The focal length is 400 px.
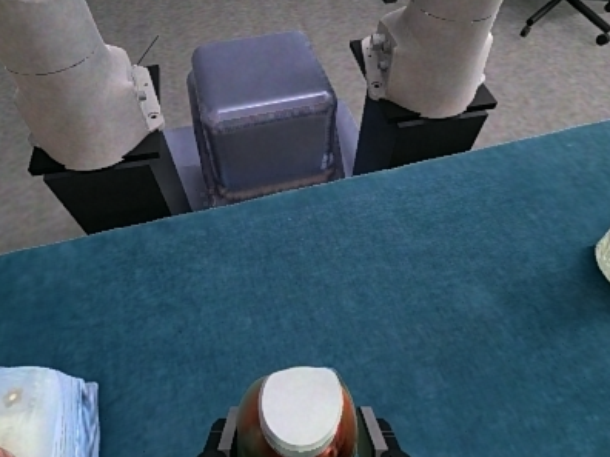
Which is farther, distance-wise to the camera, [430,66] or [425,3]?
[430,66]

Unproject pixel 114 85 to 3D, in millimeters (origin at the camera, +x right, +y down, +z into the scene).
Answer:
(-239, -181, 474)

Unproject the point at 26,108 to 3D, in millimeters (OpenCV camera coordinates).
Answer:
(-343, -150, 465)

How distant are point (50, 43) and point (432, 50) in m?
0.45

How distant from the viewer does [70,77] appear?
0.42 meters

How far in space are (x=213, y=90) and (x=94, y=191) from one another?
0.739ft

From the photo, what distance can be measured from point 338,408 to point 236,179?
545mm

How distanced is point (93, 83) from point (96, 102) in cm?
2.3

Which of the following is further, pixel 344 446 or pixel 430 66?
pixel 430 66

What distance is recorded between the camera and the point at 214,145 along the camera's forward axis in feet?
1.92

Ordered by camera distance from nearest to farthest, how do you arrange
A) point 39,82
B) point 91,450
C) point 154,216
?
point 91,450, point 39,82, point 154,216

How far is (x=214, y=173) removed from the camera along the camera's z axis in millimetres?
660

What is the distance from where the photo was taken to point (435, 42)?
19.76 inches

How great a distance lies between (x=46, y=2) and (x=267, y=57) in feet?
1.06

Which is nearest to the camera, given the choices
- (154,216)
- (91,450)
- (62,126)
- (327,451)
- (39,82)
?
(327,451)

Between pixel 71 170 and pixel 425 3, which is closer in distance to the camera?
pixel 425 3

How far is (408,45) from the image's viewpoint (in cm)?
52.6

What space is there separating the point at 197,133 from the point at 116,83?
19.5 cm

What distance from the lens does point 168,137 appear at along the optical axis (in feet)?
3.38

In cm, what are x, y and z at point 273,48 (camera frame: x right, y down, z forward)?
(-5.4, -29.9, 62.9)

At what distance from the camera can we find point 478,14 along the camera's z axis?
46.7cm

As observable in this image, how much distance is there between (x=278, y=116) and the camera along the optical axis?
569 mm

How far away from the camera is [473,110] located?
1.963 feet
